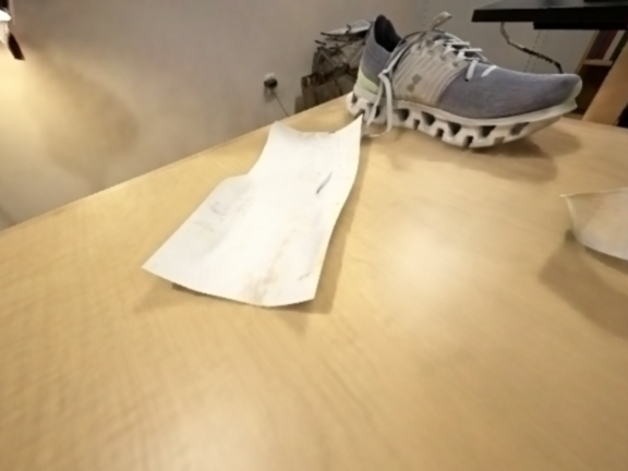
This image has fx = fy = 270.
**Question:** Find the distance between the grey blue shoe at pixel [443, 73] and the camera. Use cm. Format: JSON
**Answer:** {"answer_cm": 29.7}

**Question:** What depth would a depth sensor at the camera report for the point at [91, 16] (cm)? Format: JSON
**Answer:** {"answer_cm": 111.2}

**Question:** What's the distance to the white paper at pixel [231, 245] from the camera position (cm)? Format: JSON
**Answer:** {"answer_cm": 23.1}

